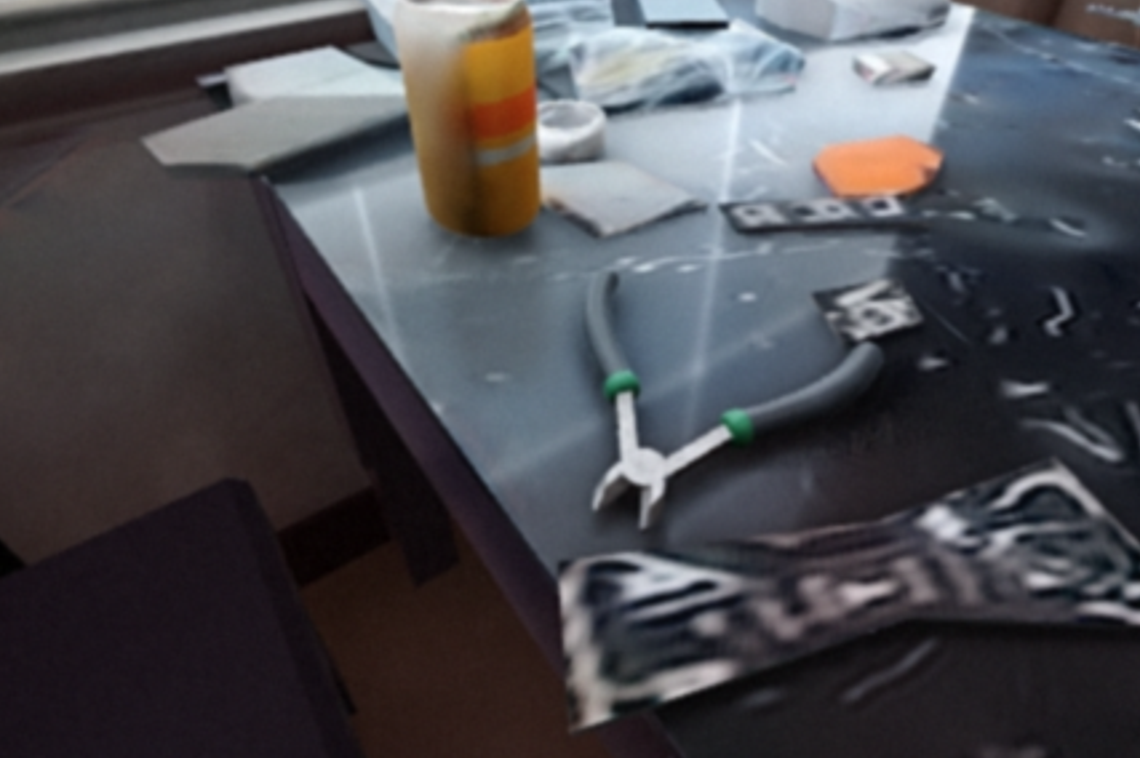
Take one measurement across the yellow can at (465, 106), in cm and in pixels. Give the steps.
Physical size ≈ 5.1 cm
Opposite edges: (408, 109), (536, 103)
Size in pixels = √((536 − 408)² + (109 − 103)²) = 128 px
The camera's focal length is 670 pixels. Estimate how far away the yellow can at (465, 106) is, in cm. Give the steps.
Depth = focal length × physical size ÷ size in pixels = 670 × 5.1 ÷ 128 = 26.7 cm
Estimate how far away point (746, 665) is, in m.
0.155
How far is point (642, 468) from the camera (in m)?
0.192
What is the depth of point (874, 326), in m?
0.247
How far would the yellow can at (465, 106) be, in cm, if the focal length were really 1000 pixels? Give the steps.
Depth = focal length × physical size ÷ size in pixels = 1000 × 5.1 ÷ 128 = 39.8 cm
